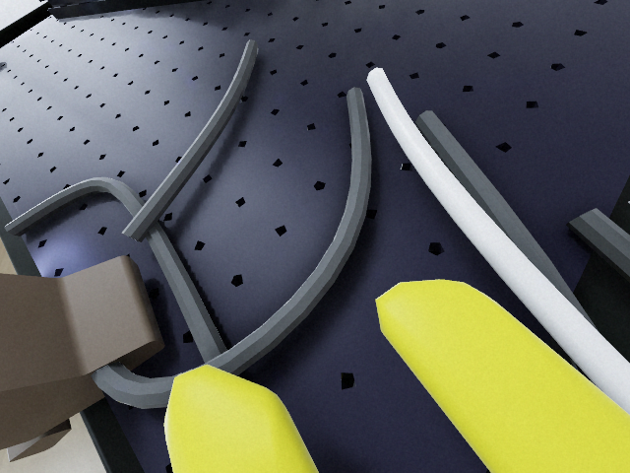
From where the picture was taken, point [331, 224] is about 11.2 centimetres away.
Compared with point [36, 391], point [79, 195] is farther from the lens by 6.9 centimetres.
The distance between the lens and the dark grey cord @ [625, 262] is 7.8 centimetres.
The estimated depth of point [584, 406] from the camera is 3.6 centimetres.
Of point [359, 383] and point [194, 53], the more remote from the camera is point [194, 53].
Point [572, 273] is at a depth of 8.7 centimetres.
